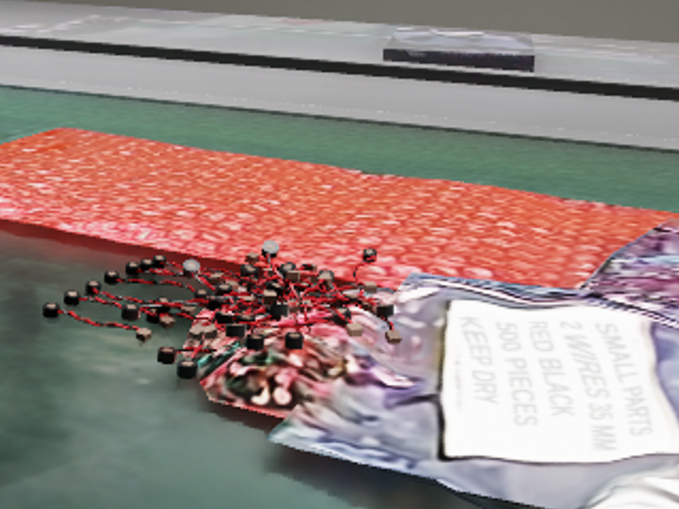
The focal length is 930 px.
How much distance separates the camera from the silver bag near (601, 441) (millimeters)?
approximately 195 millimeters
how far away is pixel (301, 228) from the camera in this shot
I need it in millimeters.
approximately 344 millimeters
Pixel (424, 226) — depth (millimeters)?
approximately 343 millimeters
Is pixel (122, 145) farther from the camera than pixel (416, 392)?
yes
Which of pixel (494, 288) and pixel (60, 148) is at the greater distance from the camera?
pixel (60, 148)
Depth reading at pixel (22, 226) (millimeters)?
approximately 339 millimeters
